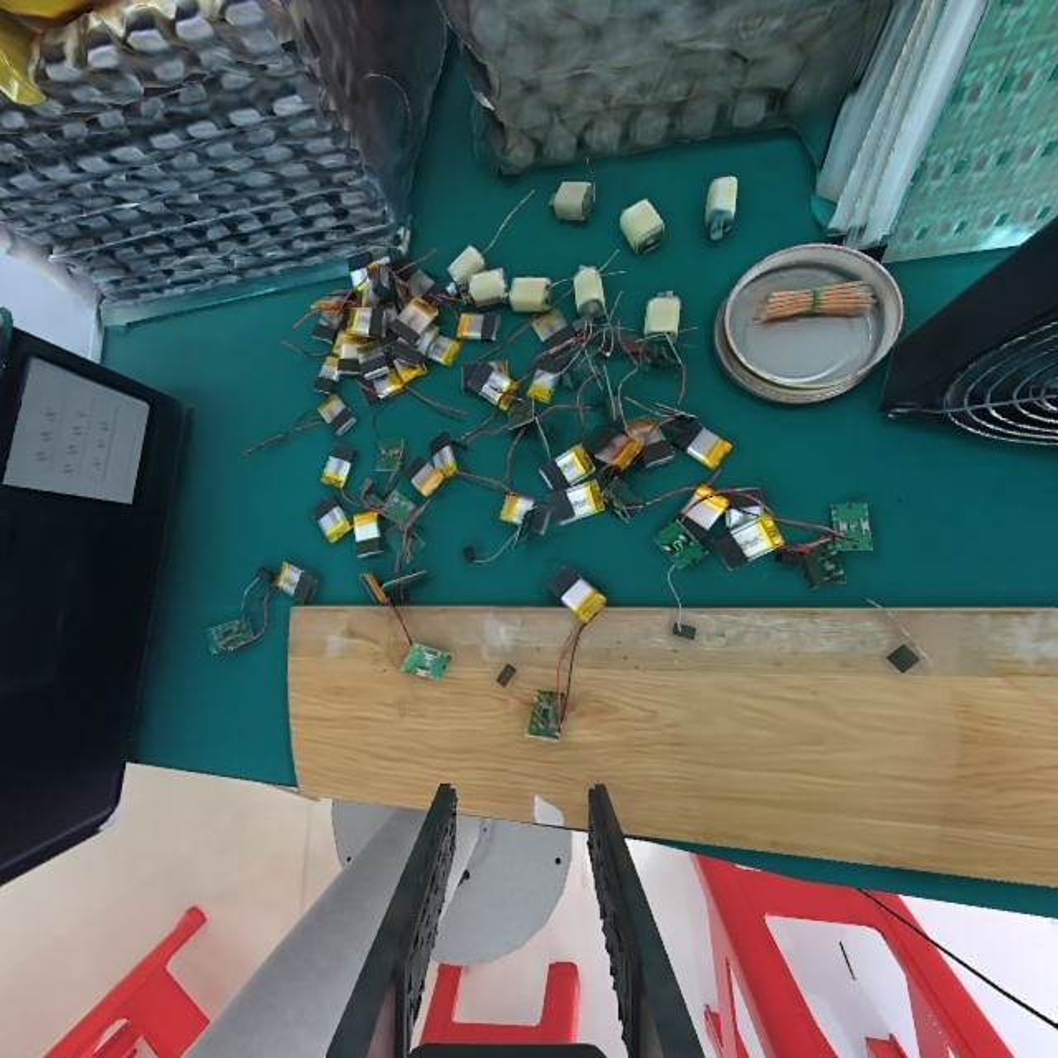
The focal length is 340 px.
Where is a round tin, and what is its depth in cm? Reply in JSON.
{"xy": [824, 333], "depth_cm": 20.3}
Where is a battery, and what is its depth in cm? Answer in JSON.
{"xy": [334, 518], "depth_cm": 24.9}
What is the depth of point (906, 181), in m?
0.181
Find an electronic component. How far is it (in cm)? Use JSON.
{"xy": [586, 605], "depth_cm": 20.1}
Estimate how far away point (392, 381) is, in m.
0.256
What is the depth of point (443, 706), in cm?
21.1
